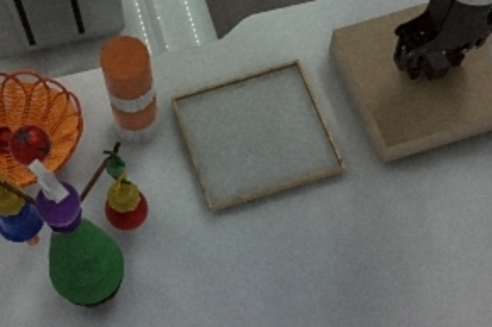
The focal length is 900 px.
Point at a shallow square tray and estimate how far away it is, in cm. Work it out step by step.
Location: (268, 141)
Edge pixels: (190, 154), (322, 114)
Apparent size = √((322 - 190)² + (154 - 114)²) = 138 px
Physical size ≈ 13.3 cm
Depth = focal length · physical size / apparent size = 900 · 13.3 / 138 = 86.7 cm
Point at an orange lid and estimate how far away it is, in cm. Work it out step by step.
Location: (121, 58)
Edge pixels: (120, 37), (133, 99)
Apparent size = √((133 - 120)² + (99 - 37)²) = 63 px
Physical size ≈ 5.6 cm
Depth = focal length · physical size / apparent size = 900 · 5.6 / 63 = 80.0 cm
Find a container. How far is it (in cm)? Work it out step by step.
Location: (133, 124)
Edge pixels: (114, 117), (157, 107)
Apparent size = √((157 - 114)² + (117 - 107)²) = 44 px
Physical size ≈ 4.1 cm
Depth = focal length · physical size / apparent size = 900 · 4.1 / 44 = 83.9 cm
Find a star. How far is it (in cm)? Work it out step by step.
Location: (60, 192)
Edge pixels: (32, 162), (61, 199)
Apparent size = √((61 - 32)² + (199 - 162)²) = 47 px
Physical size ≈ 3.2 cm
Depth = focal length · physical size / apparent size = 900 · 3.2 / 47 = 61.3 cm
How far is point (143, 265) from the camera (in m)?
0.82
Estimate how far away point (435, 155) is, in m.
0.84
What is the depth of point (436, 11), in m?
0.74
